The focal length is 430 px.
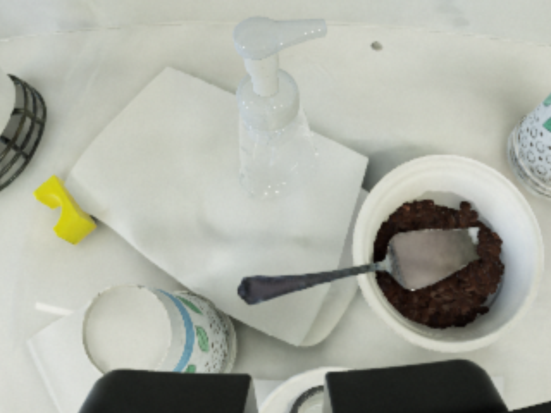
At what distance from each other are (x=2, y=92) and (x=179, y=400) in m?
0.46

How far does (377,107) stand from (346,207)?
0.392 feet

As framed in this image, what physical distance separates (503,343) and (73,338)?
382 mm

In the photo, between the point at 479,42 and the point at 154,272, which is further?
the point at 479,42

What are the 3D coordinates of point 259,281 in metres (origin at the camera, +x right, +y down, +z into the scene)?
(-0.011, 0.049, 0.278)

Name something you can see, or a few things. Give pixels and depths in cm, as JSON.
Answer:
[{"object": "white bowl", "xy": [443, 181], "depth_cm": 34.2}, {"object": "metal serving utensil", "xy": [419, 271], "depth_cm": 32.2}]

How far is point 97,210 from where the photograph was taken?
38.9 cm

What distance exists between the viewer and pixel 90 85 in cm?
46.3

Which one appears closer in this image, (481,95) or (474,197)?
(474,197)

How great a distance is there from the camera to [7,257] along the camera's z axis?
1.291 ft

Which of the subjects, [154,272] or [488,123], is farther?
[488,123]

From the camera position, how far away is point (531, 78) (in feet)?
1.37

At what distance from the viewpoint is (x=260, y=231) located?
1.243 ft

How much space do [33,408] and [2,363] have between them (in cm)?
5.7

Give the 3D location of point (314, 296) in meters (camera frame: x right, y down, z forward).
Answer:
(0.030, 0.071, 0.334)

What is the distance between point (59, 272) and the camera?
38.3 centimetres

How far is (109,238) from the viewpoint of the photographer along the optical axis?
392 millimetres

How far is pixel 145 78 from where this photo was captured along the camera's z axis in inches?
18.03
